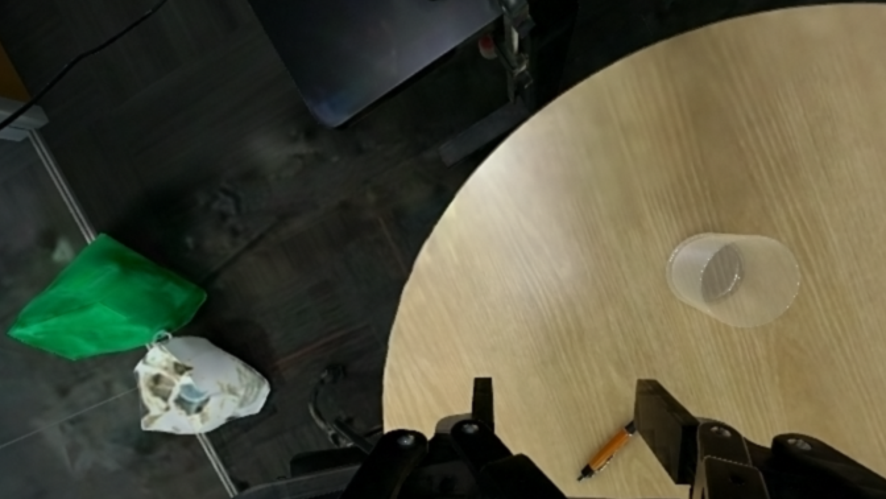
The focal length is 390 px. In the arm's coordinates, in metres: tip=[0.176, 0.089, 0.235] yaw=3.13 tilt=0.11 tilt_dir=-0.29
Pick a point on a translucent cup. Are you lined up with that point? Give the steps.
Translucent cup: pixel (760, 281)
Going straight down, the gripper lands at: (537, 285)
Error right in the image: about 0.216 m
Error up in the image: about 0.014 m
Image right, in the arm's axes = (cos(yaw), sin(yaw)) = (cos(3.13), sin(3.13)) = (-1.000, 0.012)
Image up, in the arm's axes = (-sin(yaw), cos(yaw)) = (-0.012, -1.000)
Move = error right * image right + error up * image up = 0.216 * (-1.000, 0.012) + 0.014 * (-0.012, -1.000) = (-0.216, -0.011) m
Goal = tip + move = (0.176, 0.089) + (-0.216, -0.011) = (-0.040, 0.078) m
Length of the move = sqrt((-0.216)^2 + (-0.011)^2) = 0.216 m
Lined up (within 0.02 m)? 0.216 >= 0.02, so no
